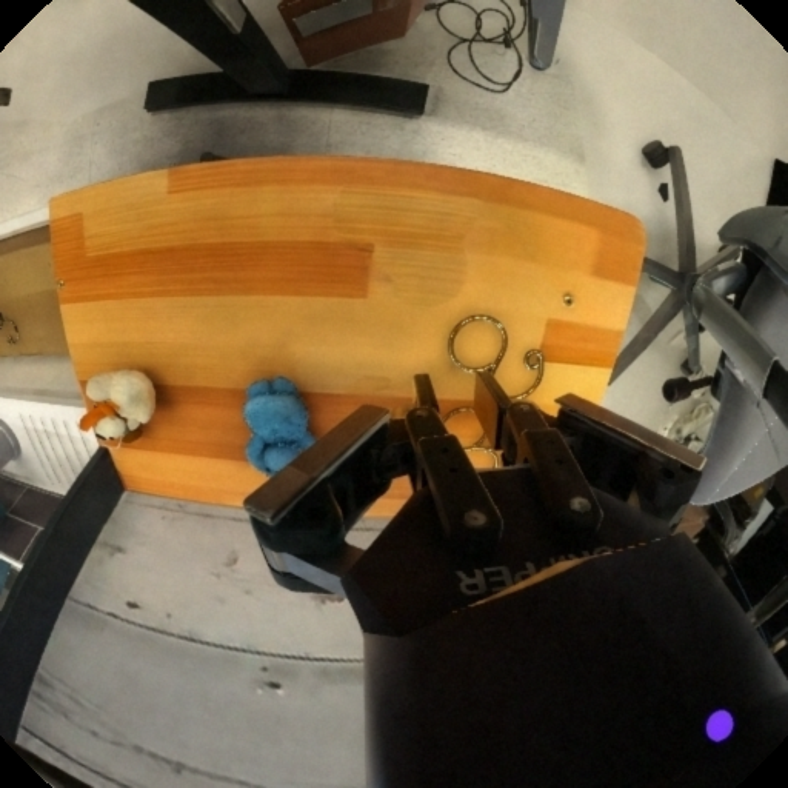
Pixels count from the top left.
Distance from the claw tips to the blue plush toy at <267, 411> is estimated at 0.103 meters.
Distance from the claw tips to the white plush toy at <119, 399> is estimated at 0.197 meters.
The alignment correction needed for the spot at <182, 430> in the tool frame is 0.178 meters to the left and 0.049 meters down.
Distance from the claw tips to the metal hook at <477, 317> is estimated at 0.052 meters.
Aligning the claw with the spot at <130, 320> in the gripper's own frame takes 0.195 meters to the left and 0.035 meters up.
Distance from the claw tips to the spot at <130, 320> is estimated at 0.202 meters.
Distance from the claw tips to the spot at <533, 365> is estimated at 0.075 meters.
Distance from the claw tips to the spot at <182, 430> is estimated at 0.189 meters.
